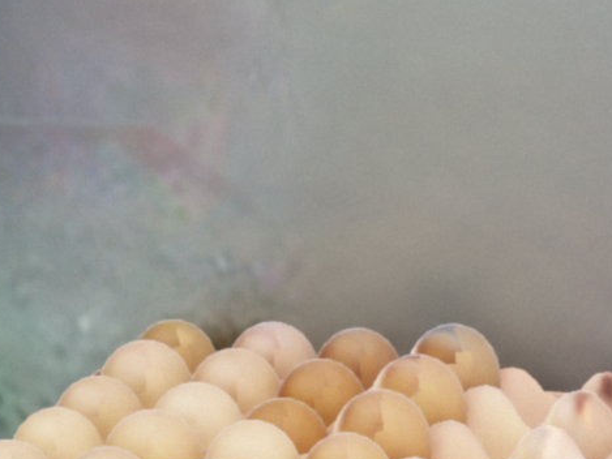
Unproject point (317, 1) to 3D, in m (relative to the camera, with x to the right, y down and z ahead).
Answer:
(0.005, -0.106, 2.207)

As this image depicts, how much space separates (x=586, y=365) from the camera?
220.8 centimetres

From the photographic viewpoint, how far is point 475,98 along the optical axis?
7.183ft

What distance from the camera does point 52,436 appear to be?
2085 mm

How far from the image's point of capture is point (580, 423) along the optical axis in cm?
211.9

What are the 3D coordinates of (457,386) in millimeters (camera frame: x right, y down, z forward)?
(68, 71, 2129)

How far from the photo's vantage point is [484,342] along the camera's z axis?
2170 mm

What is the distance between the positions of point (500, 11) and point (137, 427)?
268 millimetres

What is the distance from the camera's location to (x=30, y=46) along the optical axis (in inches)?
89.64

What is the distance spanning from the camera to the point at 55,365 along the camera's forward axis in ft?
7.63

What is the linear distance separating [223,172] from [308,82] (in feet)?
0.22

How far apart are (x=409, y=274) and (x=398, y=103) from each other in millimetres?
84

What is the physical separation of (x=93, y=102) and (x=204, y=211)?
0.07 metres

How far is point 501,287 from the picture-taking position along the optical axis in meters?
2.21

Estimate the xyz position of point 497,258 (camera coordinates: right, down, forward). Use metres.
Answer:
(0.090, 0.014, 2.210)

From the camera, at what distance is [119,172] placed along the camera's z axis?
227.8cm
